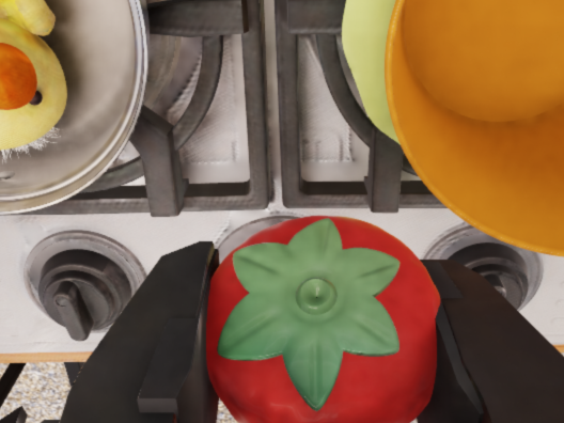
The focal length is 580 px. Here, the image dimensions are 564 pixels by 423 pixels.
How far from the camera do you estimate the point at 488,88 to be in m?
0.164

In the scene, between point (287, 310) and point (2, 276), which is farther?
point (2, 276)

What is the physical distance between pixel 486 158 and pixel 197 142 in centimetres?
10.0

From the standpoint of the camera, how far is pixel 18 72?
142 mm

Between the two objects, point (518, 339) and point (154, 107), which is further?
point (154, 107)

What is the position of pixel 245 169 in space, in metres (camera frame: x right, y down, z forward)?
(-0.013, -0.015, 0.211)

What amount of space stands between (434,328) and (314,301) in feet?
0.060

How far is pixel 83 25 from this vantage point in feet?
0.554

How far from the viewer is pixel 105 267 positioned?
22.4 cm

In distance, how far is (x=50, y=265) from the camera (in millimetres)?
224

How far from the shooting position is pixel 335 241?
90mm

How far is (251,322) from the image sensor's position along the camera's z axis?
0.085 m

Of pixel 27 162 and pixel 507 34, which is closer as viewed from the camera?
pixel 507 34

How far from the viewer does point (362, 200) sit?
0.204 metres

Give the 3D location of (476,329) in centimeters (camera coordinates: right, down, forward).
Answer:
(2.8, 1.7, 8.3)

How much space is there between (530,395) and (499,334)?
12mm

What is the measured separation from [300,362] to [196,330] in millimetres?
15
